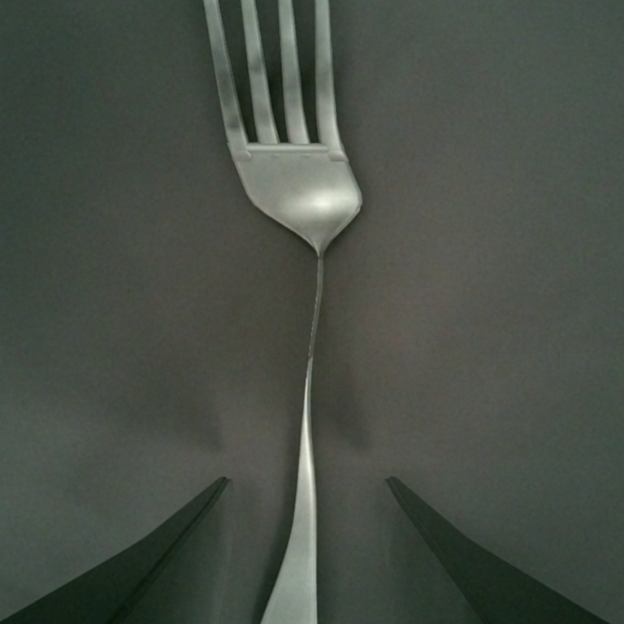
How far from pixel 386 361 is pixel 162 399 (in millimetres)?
54

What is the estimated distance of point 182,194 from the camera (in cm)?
10.5

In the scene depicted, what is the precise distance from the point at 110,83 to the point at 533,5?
8.2cm

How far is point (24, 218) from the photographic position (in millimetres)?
107

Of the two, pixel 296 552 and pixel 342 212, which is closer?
pixel 342 212

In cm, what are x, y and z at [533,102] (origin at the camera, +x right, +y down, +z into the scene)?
(4.4, -4.1, 9.9)

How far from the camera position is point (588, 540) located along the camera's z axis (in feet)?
0.435

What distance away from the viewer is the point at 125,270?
0.110m

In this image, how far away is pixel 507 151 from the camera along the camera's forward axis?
10.2 cm

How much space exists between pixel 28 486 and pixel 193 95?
0.103m

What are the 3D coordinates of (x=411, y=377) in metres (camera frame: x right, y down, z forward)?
(0.023, 0.015, 0.118)

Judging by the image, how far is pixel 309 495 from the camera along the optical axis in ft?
0.388

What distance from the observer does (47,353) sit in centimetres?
11.6

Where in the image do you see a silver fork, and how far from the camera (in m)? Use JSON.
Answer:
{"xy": [325, 178], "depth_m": 0.101}

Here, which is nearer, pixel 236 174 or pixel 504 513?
pixel 236 174

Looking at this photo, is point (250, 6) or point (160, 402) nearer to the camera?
point (250, 6)

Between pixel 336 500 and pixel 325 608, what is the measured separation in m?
0.036

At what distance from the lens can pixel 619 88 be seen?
0.324ft
